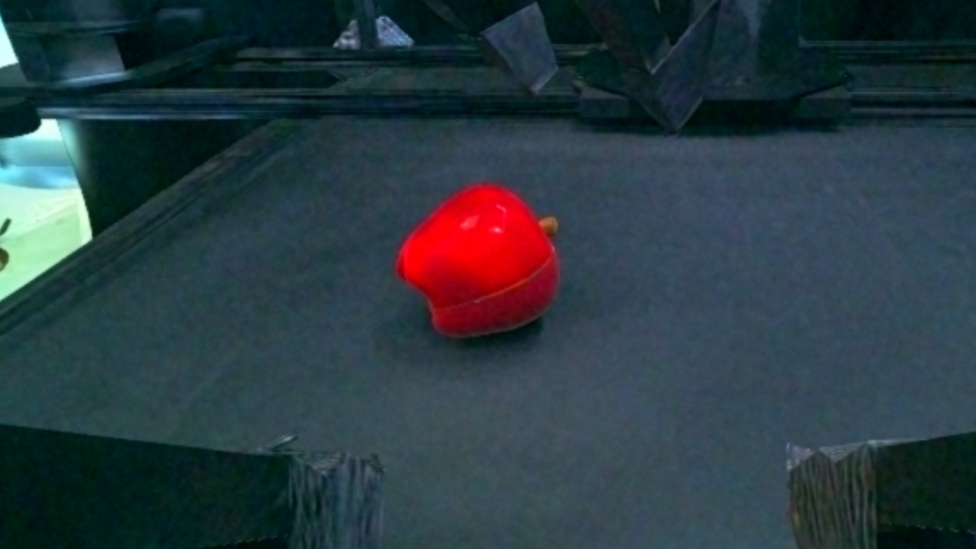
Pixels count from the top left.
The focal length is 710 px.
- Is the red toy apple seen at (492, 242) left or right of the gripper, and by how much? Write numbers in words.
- Left by three centimetres
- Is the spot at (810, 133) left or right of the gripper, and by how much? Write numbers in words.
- Right by fifteen centimetres
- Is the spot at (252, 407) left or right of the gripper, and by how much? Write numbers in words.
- Left by eleven centimetres
